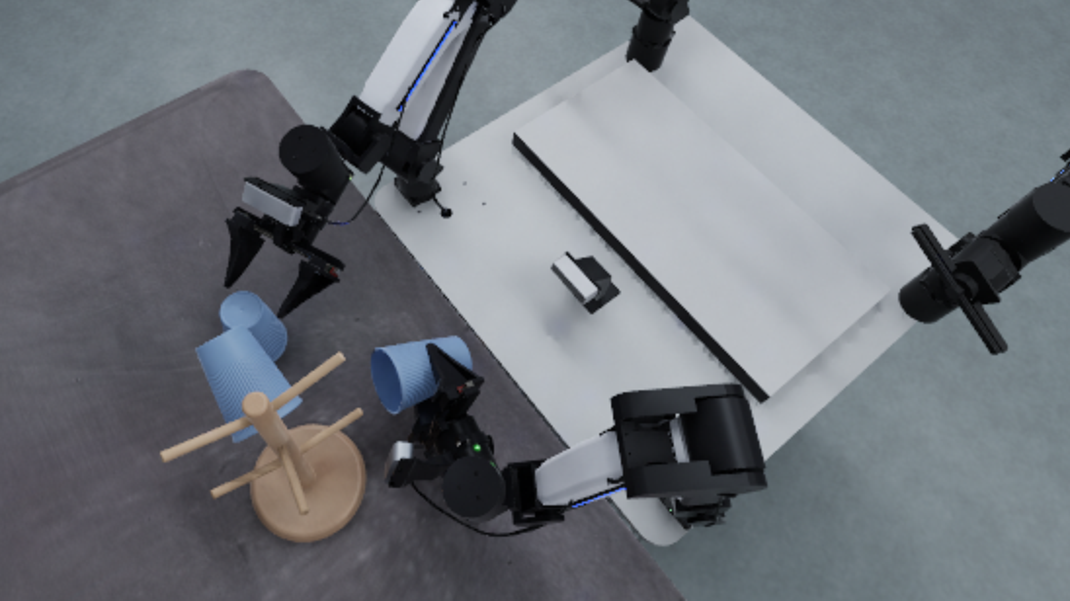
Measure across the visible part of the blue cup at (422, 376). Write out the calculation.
Actual span: about 6.8 cm
Edge pixels: (417, 341), (426, 397)
Apparent span = sqrt((426 - 417)^2 + (397 - 341)^2) = 57 px
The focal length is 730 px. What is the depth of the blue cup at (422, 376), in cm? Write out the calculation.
Depth = focal length * actual span / apparent span = 730 * 6.8 / 57 = 87.1 cm
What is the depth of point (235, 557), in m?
0.908
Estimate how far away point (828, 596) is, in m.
1.607
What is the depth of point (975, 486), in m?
1.735
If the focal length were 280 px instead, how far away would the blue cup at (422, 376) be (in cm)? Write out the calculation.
Depth = focal length * actual span / apparent span = 280 * 6.8 / 57 = 33.4 cm
